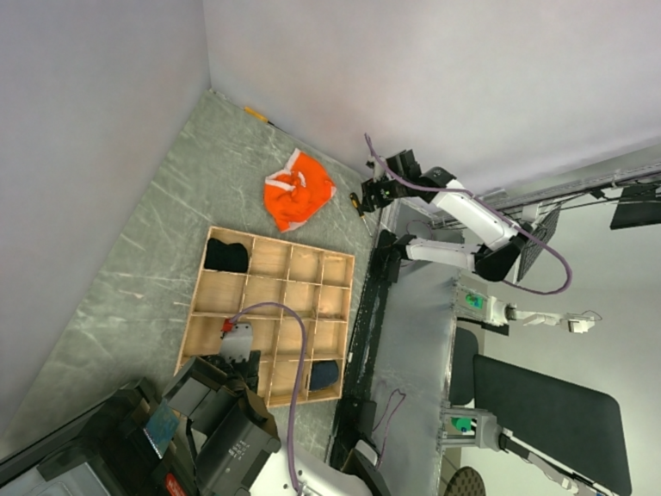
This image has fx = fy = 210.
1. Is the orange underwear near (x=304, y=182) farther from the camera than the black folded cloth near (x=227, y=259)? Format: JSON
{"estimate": true}
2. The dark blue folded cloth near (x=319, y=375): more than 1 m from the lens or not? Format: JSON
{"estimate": false}
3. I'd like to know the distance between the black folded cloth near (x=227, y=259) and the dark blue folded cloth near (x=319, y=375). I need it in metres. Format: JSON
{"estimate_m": 0.434}
